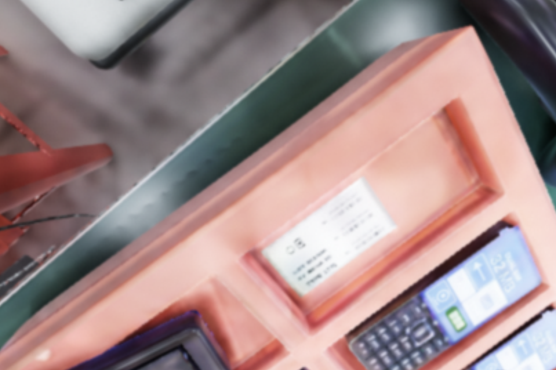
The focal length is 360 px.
length the white label at (x=338, y=243) please
Answer:
64 millimetres
Report the depth value at the white label at (x=338, y=243).
Answer:
187 millimetres
